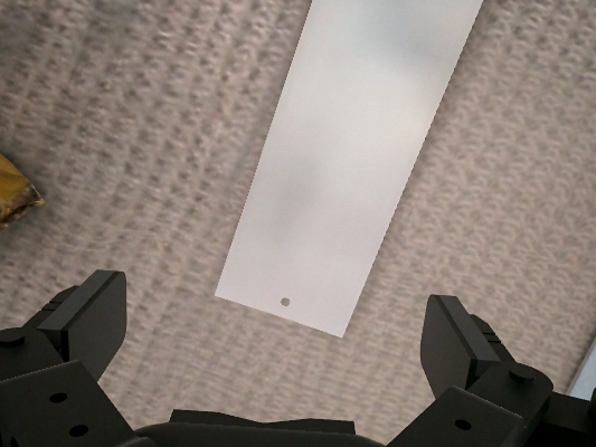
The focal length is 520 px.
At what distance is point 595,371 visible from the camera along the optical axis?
0.820 feet

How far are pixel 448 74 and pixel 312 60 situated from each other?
5.7cm

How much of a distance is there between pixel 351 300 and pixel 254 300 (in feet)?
0.150

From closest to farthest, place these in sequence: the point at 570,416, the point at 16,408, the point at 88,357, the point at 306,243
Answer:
the point at 16,408
the point at 570,416
the point at 88,357
the point at 306,243

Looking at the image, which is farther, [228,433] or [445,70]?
[445,70]

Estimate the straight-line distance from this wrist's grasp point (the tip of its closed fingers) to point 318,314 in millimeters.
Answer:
95

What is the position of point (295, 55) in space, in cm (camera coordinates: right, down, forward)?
(-0.1, -6.9, 21.3)

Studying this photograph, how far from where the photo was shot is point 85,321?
0.388 feet

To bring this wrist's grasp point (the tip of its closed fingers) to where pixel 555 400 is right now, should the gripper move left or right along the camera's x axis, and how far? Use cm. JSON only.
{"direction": "right", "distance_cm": 5.9}

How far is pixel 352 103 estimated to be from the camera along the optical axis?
21.8cm

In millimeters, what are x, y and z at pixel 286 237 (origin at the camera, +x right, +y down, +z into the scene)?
(-5, 6, 235)

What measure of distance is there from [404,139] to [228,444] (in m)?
0.168

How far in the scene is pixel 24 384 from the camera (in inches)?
3.19

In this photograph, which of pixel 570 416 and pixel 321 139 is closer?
pixel 570 416

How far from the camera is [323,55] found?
213mm

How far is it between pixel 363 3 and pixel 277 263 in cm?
11.6

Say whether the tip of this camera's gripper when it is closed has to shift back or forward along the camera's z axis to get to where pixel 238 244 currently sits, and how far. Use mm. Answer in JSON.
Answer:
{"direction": "forward", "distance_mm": 82}

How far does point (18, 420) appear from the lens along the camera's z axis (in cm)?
7.3

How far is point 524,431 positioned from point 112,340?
3.99 inches

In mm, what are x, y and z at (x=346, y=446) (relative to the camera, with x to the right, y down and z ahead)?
(8, 35, 82)

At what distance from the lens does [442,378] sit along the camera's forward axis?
0.129 metres

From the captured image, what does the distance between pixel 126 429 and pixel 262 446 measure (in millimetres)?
21

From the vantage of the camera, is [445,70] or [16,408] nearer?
[16,408]

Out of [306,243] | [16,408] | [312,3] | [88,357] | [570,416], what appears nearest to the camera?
[16,408]

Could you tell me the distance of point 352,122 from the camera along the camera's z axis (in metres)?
0.221

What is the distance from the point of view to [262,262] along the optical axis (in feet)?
0.784

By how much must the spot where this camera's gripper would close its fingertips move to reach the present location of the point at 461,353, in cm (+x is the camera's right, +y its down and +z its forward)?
(4.3, 0.5, -3.8)
